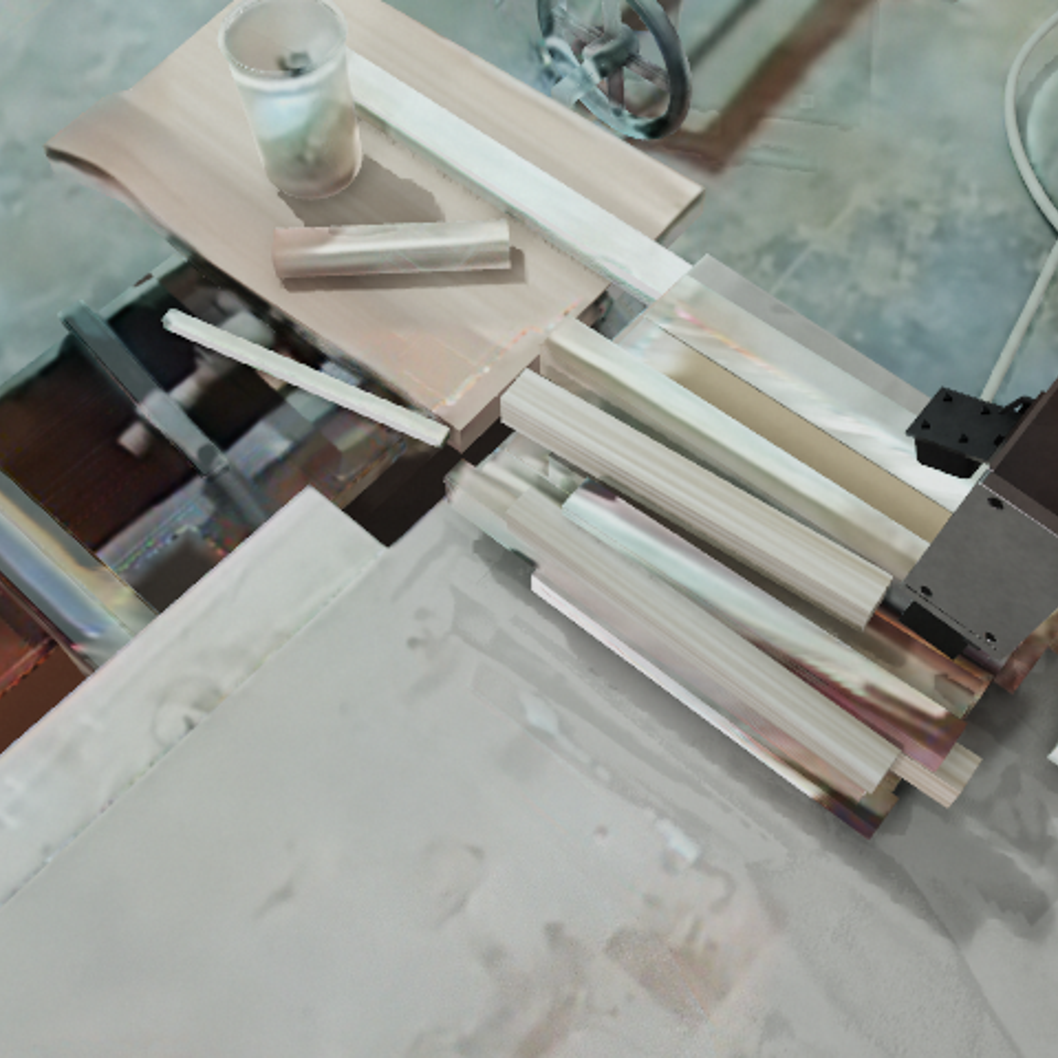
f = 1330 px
Before I do anything, I need to know how wide the pale slat at (774, 549) is. A rough figure will do. Use a full sentence.
Answer: The breadth of the pale slat at (774, 549) is about 3 centimetres.
What's the end-to-end length of the pale slat at (774, 549)? A rough figure will do. Use a full sentence.
Answer: At full length, the pale slat at (774, 549) measures close to 20 centimetres.
The long pale slat at (433, 135) and the pale slat at (774, 549): which of them is farther from the lens? Use a full sentence.
Answer: Of the long pale slat at (433, 135) and the pale slat at (774, 549), the one with the larger depth is the long pale slat.
What distance separates the slat at (935, 728) from the camera? A rough figure will do. Use a full sentence.
Answer: In this image, the depth of the slat at (935, 728) is roughly 56 centimetres.
